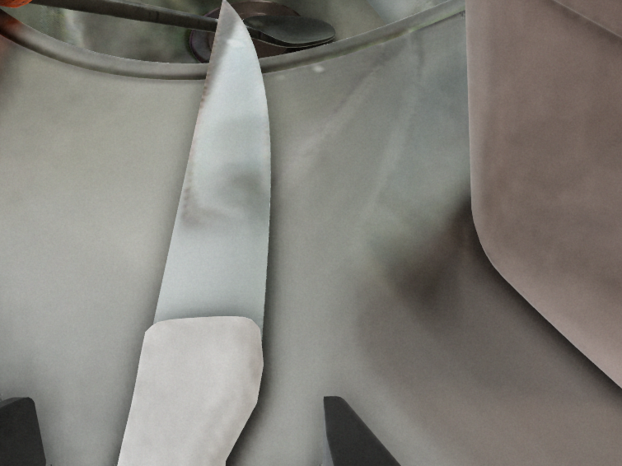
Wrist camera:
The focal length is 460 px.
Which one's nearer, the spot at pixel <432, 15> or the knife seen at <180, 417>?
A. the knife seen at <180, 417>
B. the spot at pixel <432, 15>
A
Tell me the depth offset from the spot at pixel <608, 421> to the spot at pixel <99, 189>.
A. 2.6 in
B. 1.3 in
B
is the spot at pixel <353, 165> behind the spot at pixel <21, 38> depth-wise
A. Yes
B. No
B
